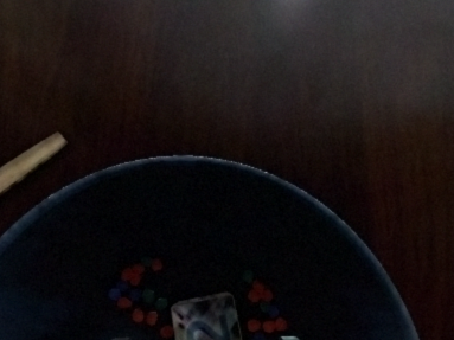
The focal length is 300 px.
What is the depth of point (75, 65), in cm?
21.2
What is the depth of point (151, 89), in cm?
20.7
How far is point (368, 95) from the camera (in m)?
0.205
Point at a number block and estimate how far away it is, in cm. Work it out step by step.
Pixel: (197, 327)
Edge pixels: (175, 339), (239, 326)
Span in pixels = √((239 − 175)² + (339 − 326)²) = 65 px
Real span ≈ 3.0 cm
Distance from the camera = focal length × real span ÷ span in pixels = 300 × 3.0 ÷ 65 = 13.8 cm
